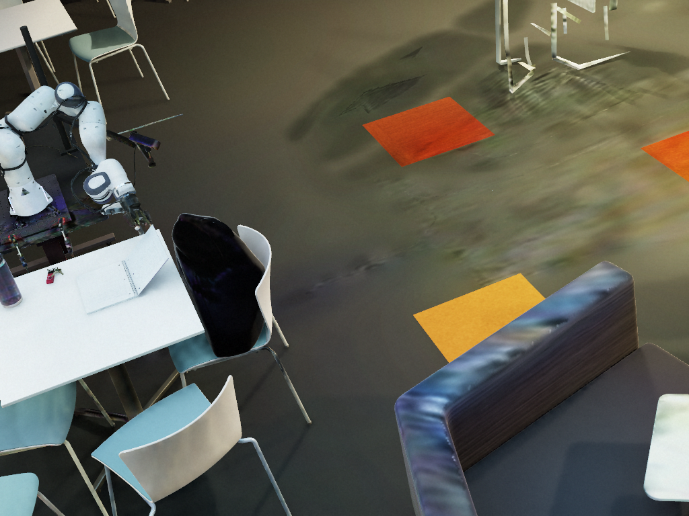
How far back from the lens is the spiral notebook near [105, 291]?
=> Roughly 11.4 ft.
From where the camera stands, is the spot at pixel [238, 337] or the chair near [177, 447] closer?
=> The chair near [177, 447].
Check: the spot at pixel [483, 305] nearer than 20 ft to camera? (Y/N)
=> Y.
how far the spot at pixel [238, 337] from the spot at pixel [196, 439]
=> Roughly 2.0 ft.
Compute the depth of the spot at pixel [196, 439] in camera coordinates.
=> Roughly 9.4 ft.
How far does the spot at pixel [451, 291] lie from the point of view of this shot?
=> Roughly 14.2 ft.
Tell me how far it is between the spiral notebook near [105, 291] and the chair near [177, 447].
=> Roughly 3.0 ft.
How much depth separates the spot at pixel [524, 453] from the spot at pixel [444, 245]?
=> Roughly 5.5 ft.
